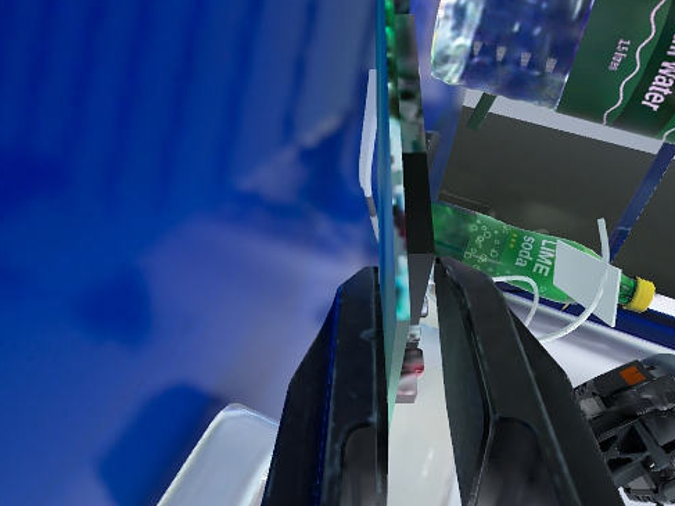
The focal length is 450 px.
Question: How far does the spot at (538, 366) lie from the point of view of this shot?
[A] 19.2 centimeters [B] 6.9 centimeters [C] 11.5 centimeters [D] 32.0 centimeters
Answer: [B] 6.9 centimeters

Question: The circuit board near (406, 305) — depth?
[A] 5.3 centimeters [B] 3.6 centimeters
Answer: [A] 5.3 centimeters

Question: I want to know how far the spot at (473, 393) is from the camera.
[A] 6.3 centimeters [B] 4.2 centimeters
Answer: [A] 6.3 centimeters

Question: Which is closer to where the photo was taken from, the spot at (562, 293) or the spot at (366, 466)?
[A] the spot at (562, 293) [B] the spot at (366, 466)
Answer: [B] the spot at (366, 466)

